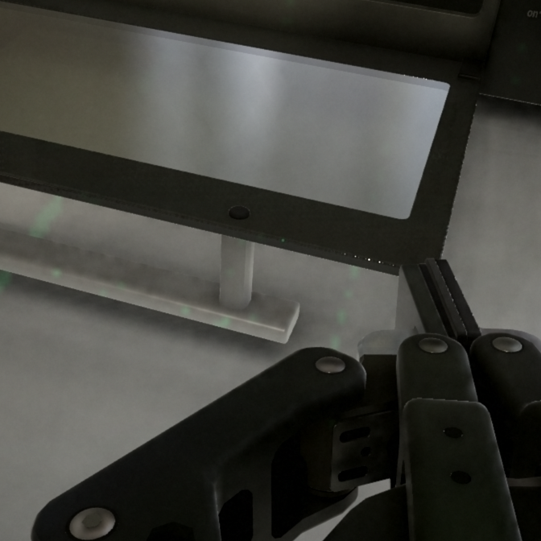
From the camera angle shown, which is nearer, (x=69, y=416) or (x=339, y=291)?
(x=69, y=416)

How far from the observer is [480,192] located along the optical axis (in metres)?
0.323

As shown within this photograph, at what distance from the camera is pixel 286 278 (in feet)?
0.931

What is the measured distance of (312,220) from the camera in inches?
9.02

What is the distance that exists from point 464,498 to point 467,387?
31 millimetres

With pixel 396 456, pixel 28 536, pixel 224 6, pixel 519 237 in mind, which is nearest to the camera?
pixel 396 456

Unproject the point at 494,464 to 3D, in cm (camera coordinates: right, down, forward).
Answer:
(2.8, 2.4, 9.0)

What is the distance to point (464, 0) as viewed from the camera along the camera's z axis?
0.373 metres

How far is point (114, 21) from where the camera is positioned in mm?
360

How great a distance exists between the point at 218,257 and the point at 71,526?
20.8cm

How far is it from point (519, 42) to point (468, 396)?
26.9cm

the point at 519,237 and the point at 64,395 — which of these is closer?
the point at 64,395

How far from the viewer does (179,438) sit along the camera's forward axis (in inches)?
4.03

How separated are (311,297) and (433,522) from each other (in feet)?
0.646

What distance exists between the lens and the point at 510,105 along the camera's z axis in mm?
372

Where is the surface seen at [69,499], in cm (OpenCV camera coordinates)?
(-2.5, 2.9, 9.1)

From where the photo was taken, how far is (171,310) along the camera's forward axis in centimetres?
25.1

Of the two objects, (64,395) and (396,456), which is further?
(64,395)

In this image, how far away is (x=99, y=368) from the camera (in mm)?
252

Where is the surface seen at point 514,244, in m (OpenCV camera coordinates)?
(0.100, -0.011, 0.300)

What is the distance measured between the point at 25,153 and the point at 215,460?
0.183 metres

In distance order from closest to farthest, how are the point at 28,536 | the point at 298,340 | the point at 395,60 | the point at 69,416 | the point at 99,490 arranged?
the point at 99,490, the point at 28,536, the point at 69,416, the point at 298,340, the point at 395,60

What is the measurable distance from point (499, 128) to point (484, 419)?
0.938ft
